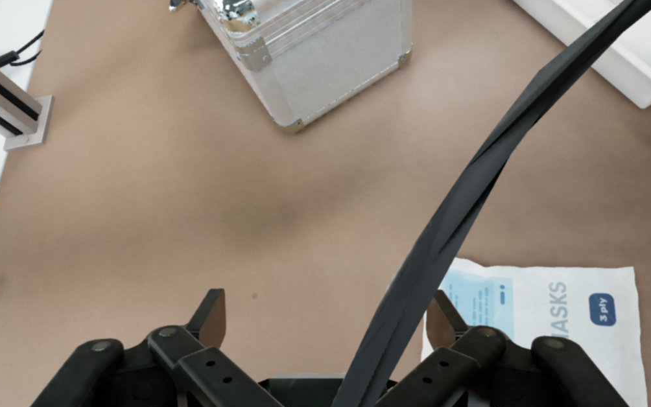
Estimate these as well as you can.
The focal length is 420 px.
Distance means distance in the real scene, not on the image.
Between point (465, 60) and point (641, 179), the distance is one hundred eighty-six millimetres.
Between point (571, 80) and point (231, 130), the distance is four hundred two millimetres.
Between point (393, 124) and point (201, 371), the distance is three hundred thirty-six millimetres.
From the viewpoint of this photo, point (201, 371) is one hundred eight millimetres away.
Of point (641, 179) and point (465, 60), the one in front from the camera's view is point (641, 179).
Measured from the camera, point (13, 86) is four hundred sixty millimetres away.
